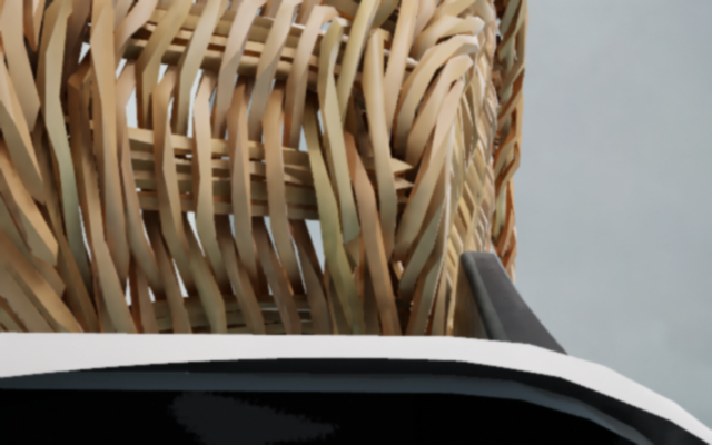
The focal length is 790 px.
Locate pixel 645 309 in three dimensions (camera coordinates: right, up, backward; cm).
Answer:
(15.9, -4.8, -43.5)

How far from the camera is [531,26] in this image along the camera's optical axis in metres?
0.430

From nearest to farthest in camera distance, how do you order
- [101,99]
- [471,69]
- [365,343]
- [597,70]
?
[365,343] < [101,99] < [471,69] < [597,70]

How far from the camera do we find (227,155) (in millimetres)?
115

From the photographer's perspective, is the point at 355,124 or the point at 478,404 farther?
the point at 355,124

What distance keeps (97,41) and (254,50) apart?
23mm

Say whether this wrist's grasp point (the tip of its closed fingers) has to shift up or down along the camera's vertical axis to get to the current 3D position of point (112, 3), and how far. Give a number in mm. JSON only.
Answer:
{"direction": "up", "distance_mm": 43}

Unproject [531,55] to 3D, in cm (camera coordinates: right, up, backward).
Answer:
(9.6, 9.1, -43.3)

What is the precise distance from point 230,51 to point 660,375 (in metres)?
0.390

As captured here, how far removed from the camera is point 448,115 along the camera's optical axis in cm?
11.5

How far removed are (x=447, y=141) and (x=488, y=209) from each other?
13.0cm

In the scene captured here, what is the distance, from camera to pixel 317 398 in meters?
0.020

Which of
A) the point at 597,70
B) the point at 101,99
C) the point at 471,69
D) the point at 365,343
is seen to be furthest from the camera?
the point at 597,70

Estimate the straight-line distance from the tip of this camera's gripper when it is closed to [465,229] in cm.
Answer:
6.5

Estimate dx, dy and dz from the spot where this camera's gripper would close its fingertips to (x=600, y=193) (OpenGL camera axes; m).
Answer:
(0.152, 0.029, -0.289)

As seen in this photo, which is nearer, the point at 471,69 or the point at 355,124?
the point at 355,124

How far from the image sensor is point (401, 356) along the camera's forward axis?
18mm

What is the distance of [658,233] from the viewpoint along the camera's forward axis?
1.394 ft

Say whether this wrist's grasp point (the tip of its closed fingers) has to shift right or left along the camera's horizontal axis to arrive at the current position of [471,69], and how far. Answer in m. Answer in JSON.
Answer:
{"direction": "right", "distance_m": 0.043}

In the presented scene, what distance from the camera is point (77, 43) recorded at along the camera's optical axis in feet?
0.357

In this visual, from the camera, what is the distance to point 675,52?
0.404m

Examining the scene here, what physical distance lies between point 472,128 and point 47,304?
102mm

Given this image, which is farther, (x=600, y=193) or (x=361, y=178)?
(x=600, y=193)

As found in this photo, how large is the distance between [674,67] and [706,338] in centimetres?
14.5

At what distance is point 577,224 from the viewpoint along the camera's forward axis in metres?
0.441

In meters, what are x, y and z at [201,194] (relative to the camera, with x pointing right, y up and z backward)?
(-0.022, 0.004, -0.111)

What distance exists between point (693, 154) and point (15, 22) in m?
0.379
